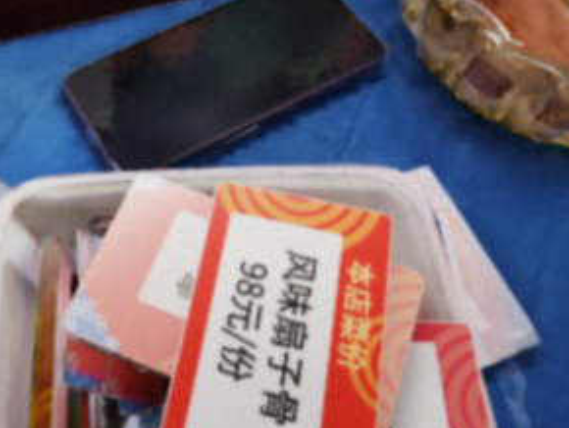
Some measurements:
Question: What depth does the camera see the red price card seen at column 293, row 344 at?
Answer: 15.0 centimeters

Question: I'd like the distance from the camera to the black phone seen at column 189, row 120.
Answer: 27.7 centimeters

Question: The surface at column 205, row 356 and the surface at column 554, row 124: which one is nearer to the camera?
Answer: The surface at column 205, row 356

